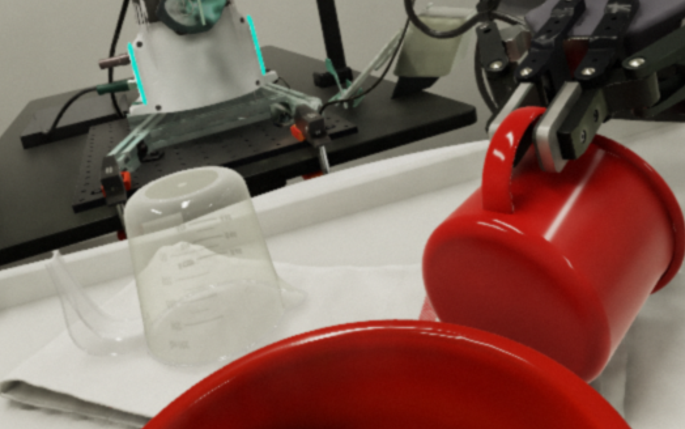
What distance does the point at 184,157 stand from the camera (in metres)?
0.690

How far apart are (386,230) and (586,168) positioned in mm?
211

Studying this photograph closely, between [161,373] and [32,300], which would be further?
[32,300]

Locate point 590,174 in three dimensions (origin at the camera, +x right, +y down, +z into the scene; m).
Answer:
(0.103, -0.019, 0.262)

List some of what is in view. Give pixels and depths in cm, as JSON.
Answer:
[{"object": "clear measuring cup", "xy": [181, 226], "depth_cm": 31.1}]

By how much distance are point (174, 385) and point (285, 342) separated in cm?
9.9

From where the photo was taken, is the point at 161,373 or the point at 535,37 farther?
the point at 161,373

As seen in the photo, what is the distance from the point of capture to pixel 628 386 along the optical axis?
11.02 inches

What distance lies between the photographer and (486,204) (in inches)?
9.72

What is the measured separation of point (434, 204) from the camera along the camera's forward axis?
487 mm

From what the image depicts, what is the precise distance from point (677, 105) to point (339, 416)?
272 mm

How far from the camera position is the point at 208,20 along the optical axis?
0.671 meters

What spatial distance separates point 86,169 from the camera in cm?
72.0

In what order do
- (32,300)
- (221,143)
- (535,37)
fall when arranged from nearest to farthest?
(535,37)
(32,300)
(221,143)

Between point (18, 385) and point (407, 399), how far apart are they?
229 mm

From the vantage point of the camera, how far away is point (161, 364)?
34.6 centimetres

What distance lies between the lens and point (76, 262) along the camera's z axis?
1.495 feet

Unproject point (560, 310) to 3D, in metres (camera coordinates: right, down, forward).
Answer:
(0.079, 0.032, 0.238)
